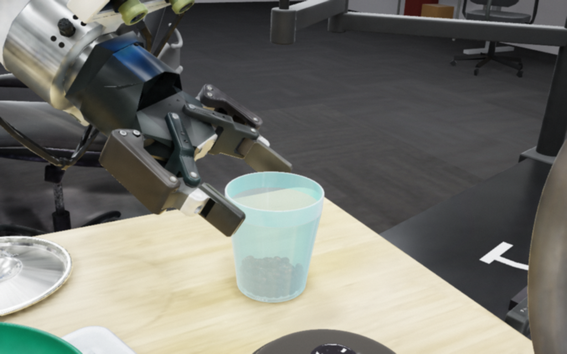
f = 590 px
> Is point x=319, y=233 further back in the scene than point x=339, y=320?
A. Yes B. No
A.
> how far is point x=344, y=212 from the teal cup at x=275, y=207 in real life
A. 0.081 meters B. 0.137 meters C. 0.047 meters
B.
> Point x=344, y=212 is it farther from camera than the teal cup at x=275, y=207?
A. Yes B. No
A.
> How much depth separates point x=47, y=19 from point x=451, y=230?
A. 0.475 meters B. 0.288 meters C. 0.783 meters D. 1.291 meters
B.
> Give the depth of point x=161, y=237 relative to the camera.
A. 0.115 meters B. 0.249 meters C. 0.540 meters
C.
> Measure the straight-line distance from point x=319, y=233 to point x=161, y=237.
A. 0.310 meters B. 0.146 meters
B.
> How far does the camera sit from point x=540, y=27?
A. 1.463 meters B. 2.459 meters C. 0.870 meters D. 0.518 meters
C.
